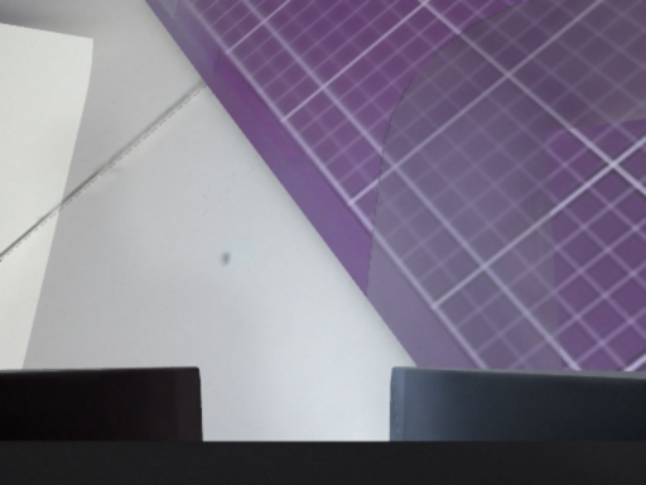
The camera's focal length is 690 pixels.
Input: Find the distance between the surface at column 379, row 144 and the camera. Reply in plain English.
Output: Roughly 25.0 cm from the viewpoint.
Input: What's the distance to the surface at column 43, row 62 from the camera position? Reply in plain English.
Output: Its depth is about 35.1 cm.
Input: The surface at column 324, row 89 nearer to the lens than the surface at column 613, row 363? Yes or no?
Output: No
Input: Can you tell me which is farther away, the surface at column 403, row 46 or the surface at column 577, row 341? Reply in plain English.
Output: The surface at column 403, row 46 sits farther back.
